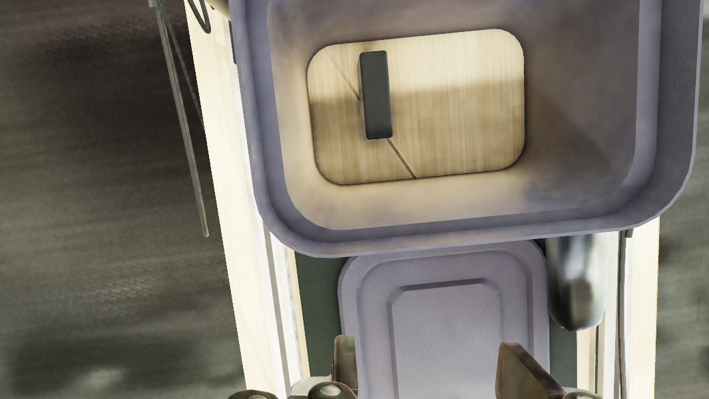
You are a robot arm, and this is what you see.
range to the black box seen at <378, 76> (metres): 0.509
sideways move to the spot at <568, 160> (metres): 0.227 to the right
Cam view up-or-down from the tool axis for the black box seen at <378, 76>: up
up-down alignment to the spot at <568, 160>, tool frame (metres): 0.065 up
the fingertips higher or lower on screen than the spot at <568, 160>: lower
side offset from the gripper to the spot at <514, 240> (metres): 0.120 to the right
